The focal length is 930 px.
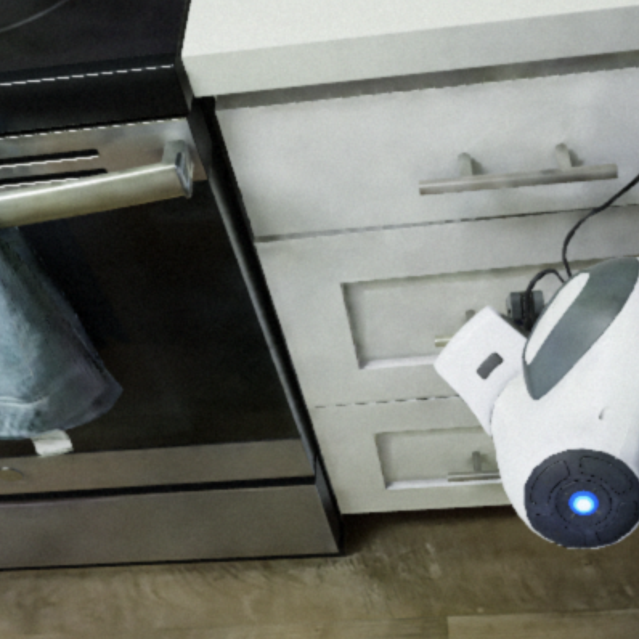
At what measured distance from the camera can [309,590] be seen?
1.358m

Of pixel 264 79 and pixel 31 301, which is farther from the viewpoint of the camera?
pixel 31 301

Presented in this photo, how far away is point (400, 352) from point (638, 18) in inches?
18.10

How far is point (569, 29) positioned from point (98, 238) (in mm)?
424

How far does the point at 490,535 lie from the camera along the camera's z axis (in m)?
1.363

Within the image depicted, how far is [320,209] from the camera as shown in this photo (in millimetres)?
794

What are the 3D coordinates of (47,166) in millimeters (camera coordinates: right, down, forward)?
(-215, -121, 730)

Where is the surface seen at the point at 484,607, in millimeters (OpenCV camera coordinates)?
(226, 394, 1306)

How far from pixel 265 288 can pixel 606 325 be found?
434mm

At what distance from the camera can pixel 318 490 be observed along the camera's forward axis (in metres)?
1.198

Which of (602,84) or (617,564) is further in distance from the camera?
(617,564)

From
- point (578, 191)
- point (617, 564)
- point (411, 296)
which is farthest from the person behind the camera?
point (617, 564)

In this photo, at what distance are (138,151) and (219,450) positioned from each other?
492 mm

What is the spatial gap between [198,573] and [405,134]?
0.887 metres

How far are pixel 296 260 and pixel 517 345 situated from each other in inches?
9.71

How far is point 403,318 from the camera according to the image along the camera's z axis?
3.071 feet

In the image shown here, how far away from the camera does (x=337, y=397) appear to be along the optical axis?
104.0 centimetres

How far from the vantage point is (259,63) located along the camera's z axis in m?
0.649

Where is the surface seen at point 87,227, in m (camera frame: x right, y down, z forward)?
(-0.198, -0.079, 0.791)

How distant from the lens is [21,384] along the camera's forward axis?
2.770ft

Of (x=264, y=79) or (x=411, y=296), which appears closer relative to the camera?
(x=264, y=79)

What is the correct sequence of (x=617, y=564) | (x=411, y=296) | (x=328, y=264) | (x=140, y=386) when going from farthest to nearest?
1. (x=617, y=564)
2. (x=140, y=386)
3. (x=411, y=296)
4. (x=328, y=264)

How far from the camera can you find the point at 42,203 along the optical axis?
2.286ft
